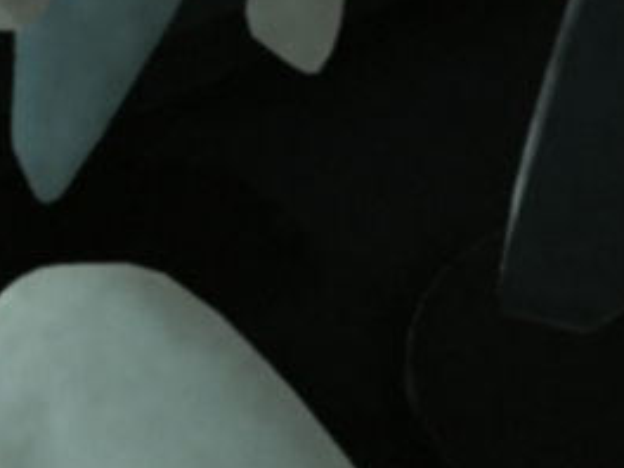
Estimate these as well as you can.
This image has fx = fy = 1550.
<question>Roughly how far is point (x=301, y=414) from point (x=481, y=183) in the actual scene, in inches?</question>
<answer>4 inches.</answer>
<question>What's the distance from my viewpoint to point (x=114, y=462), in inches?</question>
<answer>7 inches.</answer>
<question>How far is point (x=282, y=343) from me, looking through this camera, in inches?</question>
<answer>9 inches.</answer>
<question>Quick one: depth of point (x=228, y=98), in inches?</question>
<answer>12 inches.</answer>
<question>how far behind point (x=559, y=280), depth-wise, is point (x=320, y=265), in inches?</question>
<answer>5 inches.</answer>
